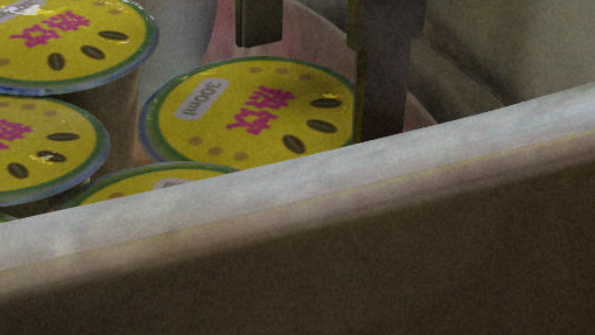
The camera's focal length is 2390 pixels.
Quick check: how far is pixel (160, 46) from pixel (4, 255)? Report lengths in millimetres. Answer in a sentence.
My estimate is 479 millimetres.
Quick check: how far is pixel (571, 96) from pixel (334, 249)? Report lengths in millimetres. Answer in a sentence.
My estimate is 98 millimetres.
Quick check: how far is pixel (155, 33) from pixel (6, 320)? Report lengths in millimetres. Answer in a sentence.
My estimate is 335 millimetres.
